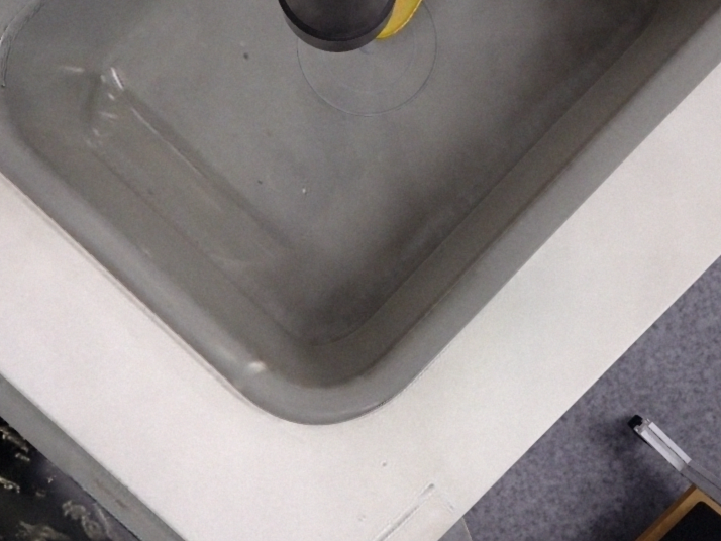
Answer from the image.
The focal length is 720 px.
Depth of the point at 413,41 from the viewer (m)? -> 0.297
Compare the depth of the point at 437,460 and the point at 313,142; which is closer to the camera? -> point at 437,460
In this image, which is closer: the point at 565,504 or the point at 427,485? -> point at 427,485
